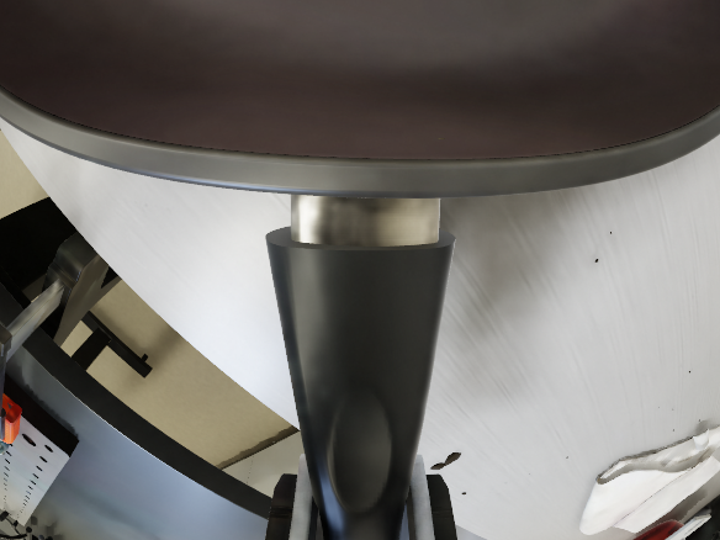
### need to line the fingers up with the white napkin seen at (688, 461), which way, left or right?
Right!

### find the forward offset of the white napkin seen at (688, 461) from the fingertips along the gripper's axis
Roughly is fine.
5 cm along the approach axis.

